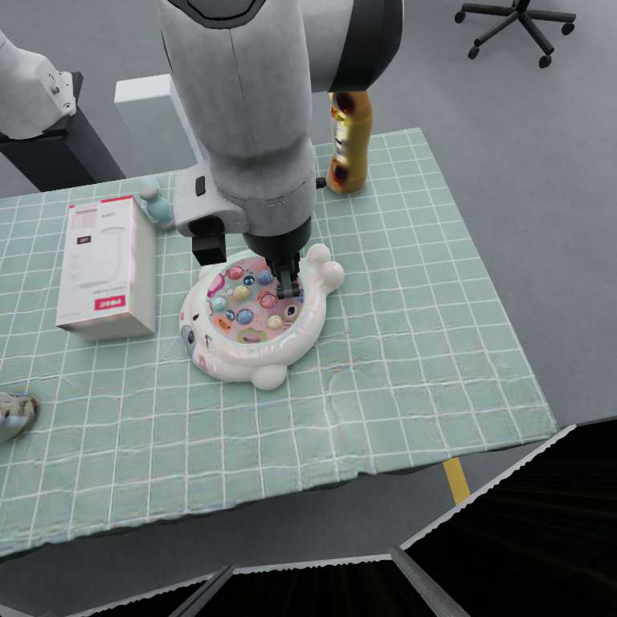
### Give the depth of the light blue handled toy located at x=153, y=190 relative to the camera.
21.9 inches.

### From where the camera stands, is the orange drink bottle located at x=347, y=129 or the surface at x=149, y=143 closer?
The orange drink bottle located at x=347, y=129.

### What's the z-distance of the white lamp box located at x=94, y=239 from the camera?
20.1 inches.

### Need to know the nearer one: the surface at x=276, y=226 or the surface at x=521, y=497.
The surface at x=276, y=226.

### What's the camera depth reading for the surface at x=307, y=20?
9.7 inches.

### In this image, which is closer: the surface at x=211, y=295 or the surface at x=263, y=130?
The surface at x=263, y=130.

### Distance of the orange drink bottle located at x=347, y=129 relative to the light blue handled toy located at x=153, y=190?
12.6 inches.

